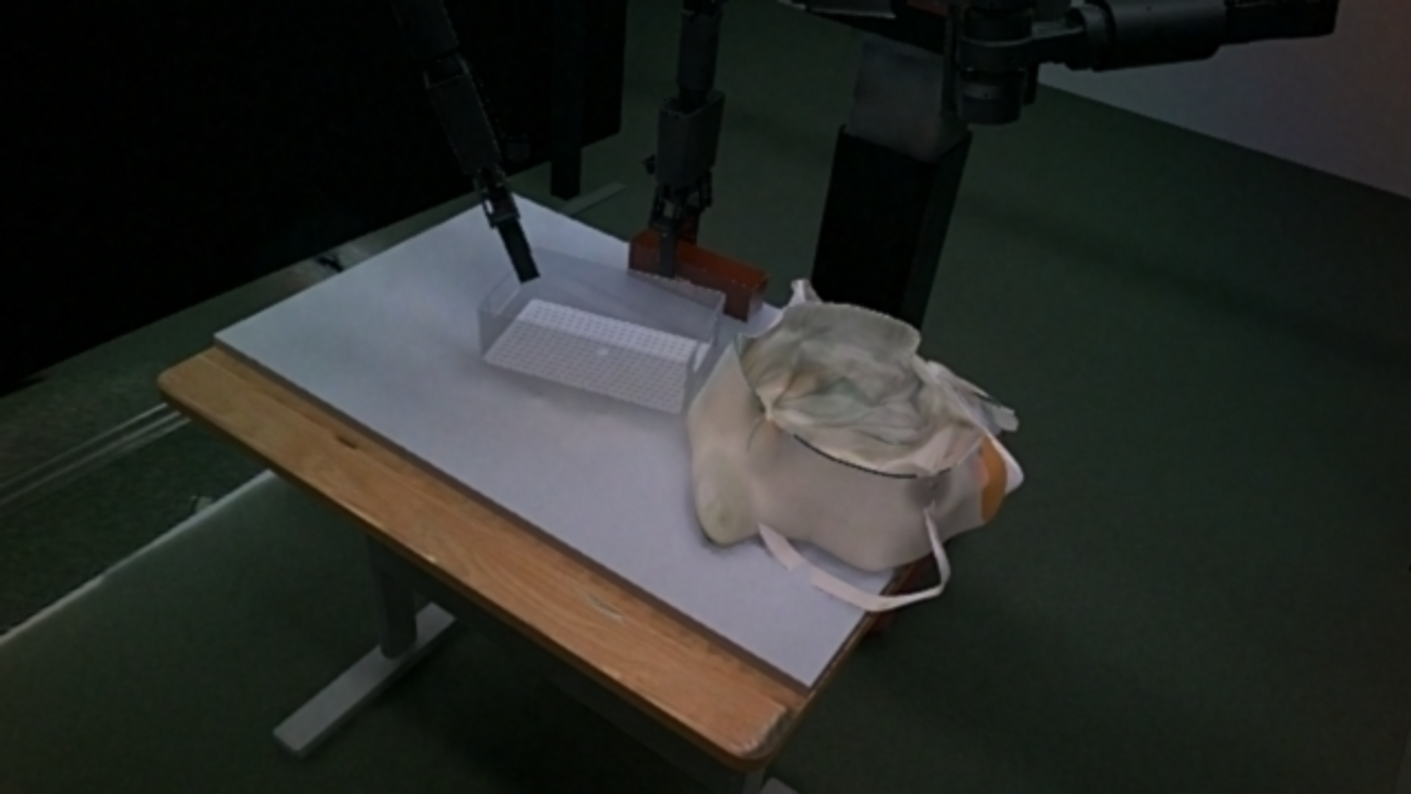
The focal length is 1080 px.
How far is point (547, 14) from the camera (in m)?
2.845
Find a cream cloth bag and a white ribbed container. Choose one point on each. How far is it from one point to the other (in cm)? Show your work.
Cream cloth bag: at (823, 378), depth ≈ 125.1 cm
White ribbed container: at (644, 345), depth ≈ 130.6 cm
Gap across the image ≈ 21.4 cm
Depth gap = 130.6 - 125.1 = 5.5 cm
Distance = √(gap across the image² + depth gap²) = √(21.4² + 5.5²) = 22.1 cm
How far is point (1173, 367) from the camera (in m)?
2.587
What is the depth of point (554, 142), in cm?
285.6
